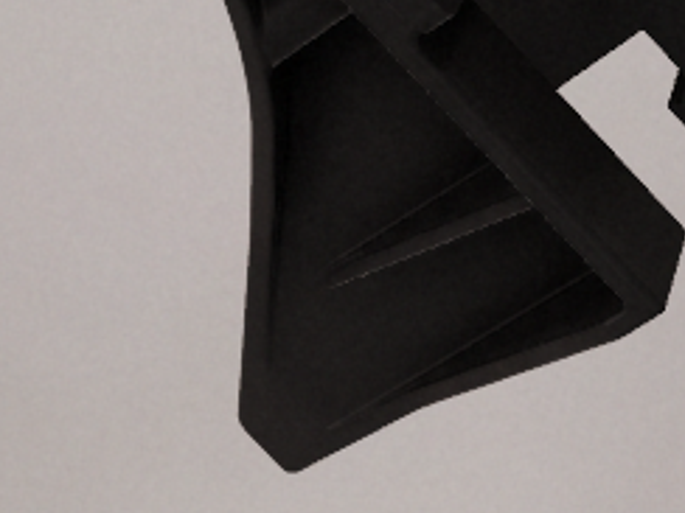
- depth check: the spot at pixel x=94, y=79 vs the spot at pixel x=515, y=312, which is farther
- the spot at pixel x=94, y=79
- How far does the camera sit from the spot at pixel x=408, y=239?
- 659 mm
- Which has the larger depth value, the spot at pixel x=658, y=208 or the spot at pixel x=602, y=489?
- the spot at pixel x=602, y=489
